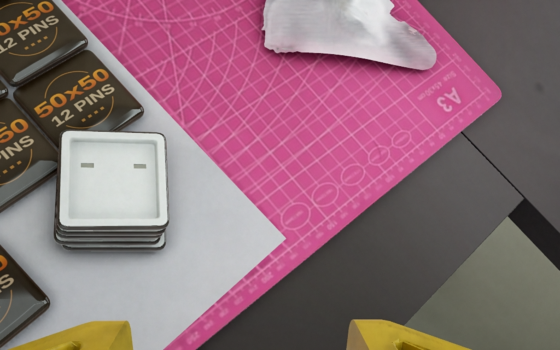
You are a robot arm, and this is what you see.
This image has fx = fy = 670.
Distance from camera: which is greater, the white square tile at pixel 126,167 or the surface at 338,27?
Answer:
surface at 338,27
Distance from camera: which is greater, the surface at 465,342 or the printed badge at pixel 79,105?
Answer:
surface at 465,342
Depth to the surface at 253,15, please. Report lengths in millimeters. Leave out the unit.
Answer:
420
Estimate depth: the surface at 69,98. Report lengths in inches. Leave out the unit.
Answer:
14
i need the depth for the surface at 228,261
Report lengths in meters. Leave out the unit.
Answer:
0.35
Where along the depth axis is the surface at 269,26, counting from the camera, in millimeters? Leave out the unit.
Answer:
409
